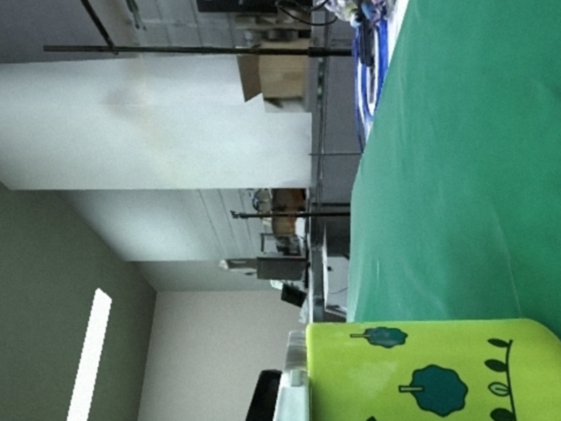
### In this image, which is closer: the surface at (x=382, y=358) or the surface at (x=253, y=402)?
Options: the surface at (x=253, y=402) | the surface at (x=382, y=358)
the surface at (x=382, y=358)

### I want the one farther from the camera, the surface at (x=415, y=133) or the surface at (x=521, y=98).
Options: the surface at (x=415, y=133) | the surface at (x=521, y=98)
the surface at (x=415, y=133)

### How far is the surface at (x=521, y=98) from the surface at (x=253, y=402)?
Options: 2.63 m | 1.54 m | 0.90 m | 0.52 m
1.54 m

### depth check: the surface at (x=441, y=291) vs the surface at (x=239, y=18), which is farther
Options: the surface at (x=239, y=18) | the surface at (x=441, y=291)
the surface at (x=239, y=18)

### Give me the range from the camera to the surface at (x=392, y=305).
Options: 1.04 m | 0.69 m | 1.59 m | 0.45 m
0.45 m

### I want to know how far the surface at (x=441, y=291) is from the surface at (x=239, y=18).
Options: 5.47 m | 3.15 m | 1.82 m
1.82 m

